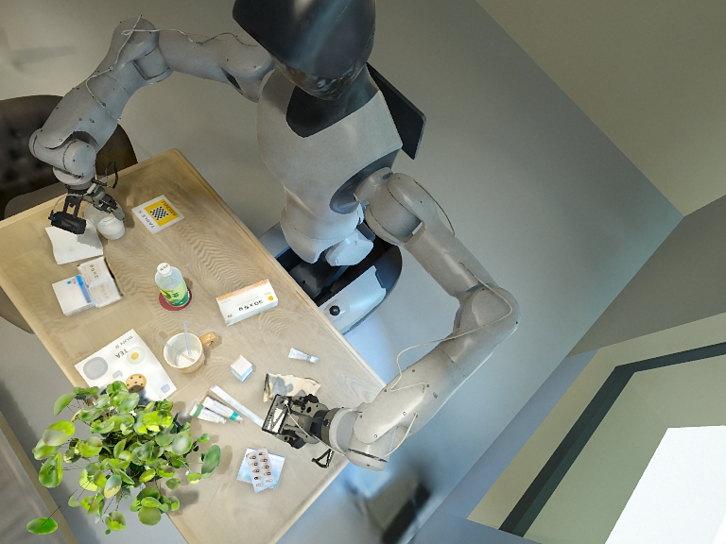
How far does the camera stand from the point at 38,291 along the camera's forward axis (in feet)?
3.377

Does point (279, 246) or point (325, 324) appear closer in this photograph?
point (325, 324)

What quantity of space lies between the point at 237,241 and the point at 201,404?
1.712 feet

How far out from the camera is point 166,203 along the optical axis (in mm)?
1236

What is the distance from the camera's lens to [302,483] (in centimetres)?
100.8

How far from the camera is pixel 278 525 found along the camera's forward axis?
95.5 centimetres

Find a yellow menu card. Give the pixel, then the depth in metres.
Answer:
(160, 219), 1.207 metres

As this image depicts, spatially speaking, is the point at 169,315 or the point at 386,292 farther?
the point at 386,292

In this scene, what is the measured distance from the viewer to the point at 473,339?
26.59 inches

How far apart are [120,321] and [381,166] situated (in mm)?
856

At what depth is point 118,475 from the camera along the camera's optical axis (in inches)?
26.65

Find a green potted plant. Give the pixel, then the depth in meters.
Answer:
(142, 448), 0.766 meters

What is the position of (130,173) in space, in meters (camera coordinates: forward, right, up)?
(1.249, -0.779, 0.332)

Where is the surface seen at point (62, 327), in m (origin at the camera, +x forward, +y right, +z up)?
(1.009, -0.815, -0.150)

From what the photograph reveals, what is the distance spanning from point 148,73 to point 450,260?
0.861m

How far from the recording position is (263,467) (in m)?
0.971

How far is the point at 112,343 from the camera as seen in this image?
1023 mm

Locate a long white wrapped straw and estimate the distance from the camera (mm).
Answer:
[260, 421], 1038 mm

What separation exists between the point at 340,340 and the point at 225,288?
401 mm

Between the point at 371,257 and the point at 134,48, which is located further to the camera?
the point at 371,257
